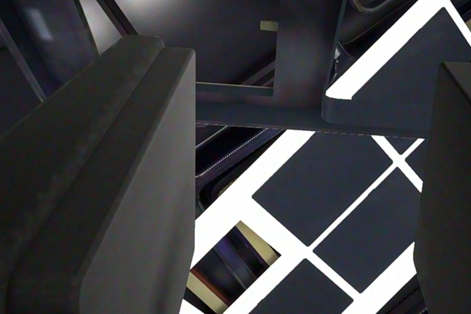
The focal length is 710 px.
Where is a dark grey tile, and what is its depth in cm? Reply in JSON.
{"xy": [361, 247], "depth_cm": 24.8}
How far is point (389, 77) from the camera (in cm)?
22.4
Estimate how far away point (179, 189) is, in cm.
6.0
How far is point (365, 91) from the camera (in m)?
0.222
